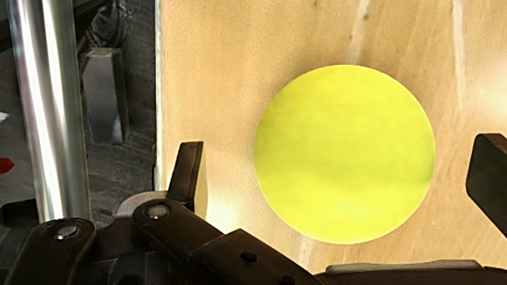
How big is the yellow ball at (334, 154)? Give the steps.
True span ≈ 5.5 cm
Endpoints: (253, 154), (435, 154)
Span in pixels = 435 - 253 = 182 px
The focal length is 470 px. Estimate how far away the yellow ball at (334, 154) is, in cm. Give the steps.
Distance from the camera = focal length · true span / span in pixels = 470 · 5.5 / 182 = 14.2 cm
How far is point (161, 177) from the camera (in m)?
0.216
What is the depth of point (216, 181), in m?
0.196
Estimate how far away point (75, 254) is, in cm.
9.0
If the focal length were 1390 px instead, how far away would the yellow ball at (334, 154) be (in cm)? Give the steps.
Distance from the camera = focal length · true span / span in pixels = 1390 · 5.5 / 182 = 42.0 cm
